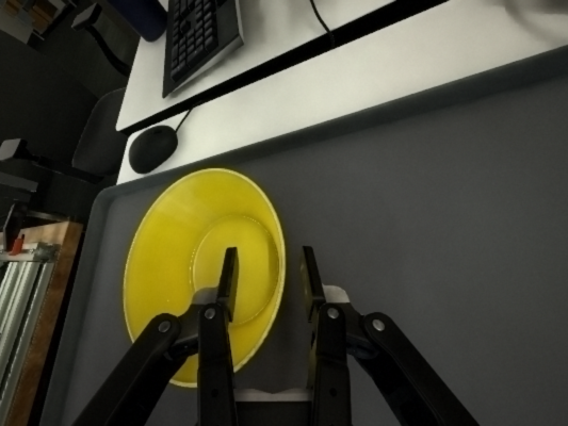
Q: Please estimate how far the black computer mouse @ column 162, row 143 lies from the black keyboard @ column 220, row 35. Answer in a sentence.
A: The actual distance between the black computer mouse @ column 162, row 143 and the black keyboard @ column 220, row 35 is close to 7.1 in.
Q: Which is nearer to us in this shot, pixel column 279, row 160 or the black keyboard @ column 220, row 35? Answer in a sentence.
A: Of pixel column 279, row 160 and the black keyboard @ column 220, row 35, the camera is closer to pixel column 279, row 160.
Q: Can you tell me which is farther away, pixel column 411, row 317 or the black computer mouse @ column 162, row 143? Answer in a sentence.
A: Between the black computer mouse @ column 162, row 143 and pixel column 411, row 317, the one that lies farther from the camera is the black computer mouse @ column 162, row 143.
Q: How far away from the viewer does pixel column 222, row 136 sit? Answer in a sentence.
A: The depth of pixel column 222, row 136 is 11.9 in.
